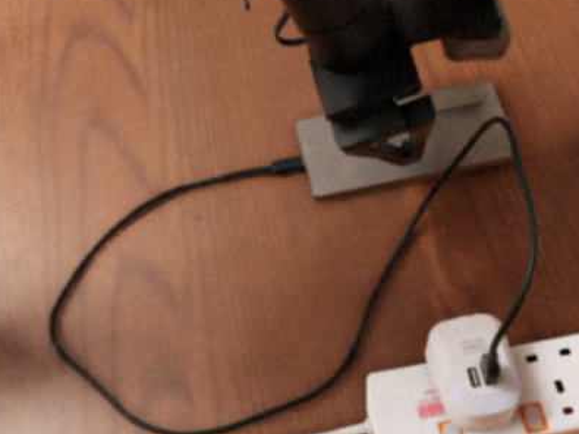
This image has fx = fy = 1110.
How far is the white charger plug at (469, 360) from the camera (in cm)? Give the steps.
Physical size ≈ 7.3 cm
Opposite edges: (457, 318), (490, 429)
Apparent size = sqrt((490 - 457)^2 + (429 - 318)^2) = 116 px
Distance = focal length * physical size / apparent size = 1110 * 7.3 / 116 = 69.9 cm
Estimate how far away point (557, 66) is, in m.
0.892
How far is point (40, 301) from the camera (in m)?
0.834
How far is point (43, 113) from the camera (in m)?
0.925
